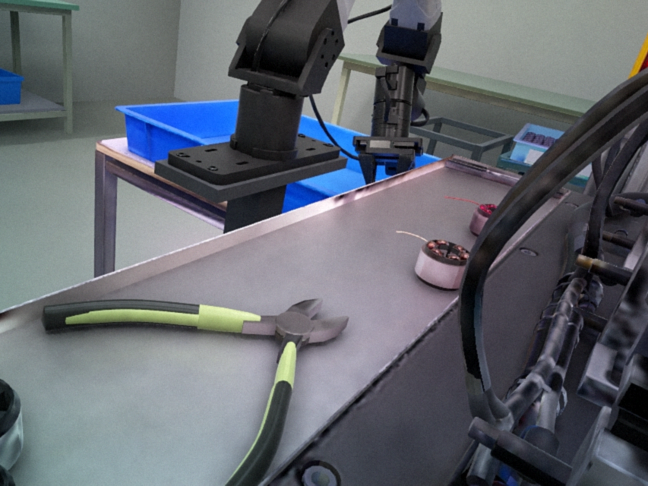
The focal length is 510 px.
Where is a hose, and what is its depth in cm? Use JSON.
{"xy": [507, 219], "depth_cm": 14.7}
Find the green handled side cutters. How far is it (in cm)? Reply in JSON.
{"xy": [292, 334], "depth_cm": 26.1}
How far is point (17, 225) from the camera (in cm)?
205.7
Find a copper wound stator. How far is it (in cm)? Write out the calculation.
Position in the image: (438, 271)
Edges: (420, 280), (433, 239)
Span in pixels = sqrt((433 - 420)^2 + (280 - 239)^2) = 43 px
True span ≈ 3.2 cm
Distance from the camera = focal length * true span / span in pixels = 510 * 3.2 / 43 = 38.0 cm
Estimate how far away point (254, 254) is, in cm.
35.7
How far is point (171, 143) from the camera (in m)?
0.84
